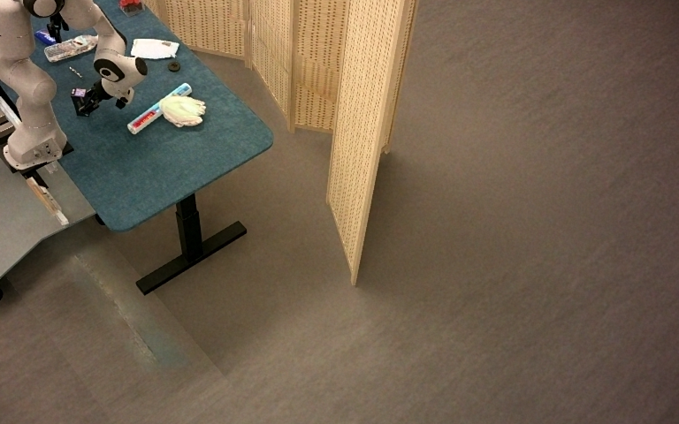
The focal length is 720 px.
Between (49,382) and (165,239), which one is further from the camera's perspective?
(165,239)

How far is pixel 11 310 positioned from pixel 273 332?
44.14 inches

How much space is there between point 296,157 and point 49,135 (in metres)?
1.409

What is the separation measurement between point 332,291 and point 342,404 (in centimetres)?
53.5

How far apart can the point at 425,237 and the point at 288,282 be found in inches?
28.12

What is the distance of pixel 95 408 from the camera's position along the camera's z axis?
2857mm

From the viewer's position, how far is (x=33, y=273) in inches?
125.71

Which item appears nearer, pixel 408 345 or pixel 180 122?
pixel 180 122

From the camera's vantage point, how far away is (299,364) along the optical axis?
3.045 m

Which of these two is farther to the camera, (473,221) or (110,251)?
(473,221)

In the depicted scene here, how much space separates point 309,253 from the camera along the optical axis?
3384 millimetres

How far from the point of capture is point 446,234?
3518mm

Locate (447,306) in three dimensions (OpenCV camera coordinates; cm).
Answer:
(49.3, 43.3, 327.5)

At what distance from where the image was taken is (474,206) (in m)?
3.638

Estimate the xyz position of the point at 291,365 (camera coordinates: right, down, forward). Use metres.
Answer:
(-0.204, 0.648, 3.039)

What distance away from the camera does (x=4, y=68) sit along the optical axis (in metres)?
2.358

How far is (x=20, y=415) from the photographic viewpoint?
281.5 centimetres

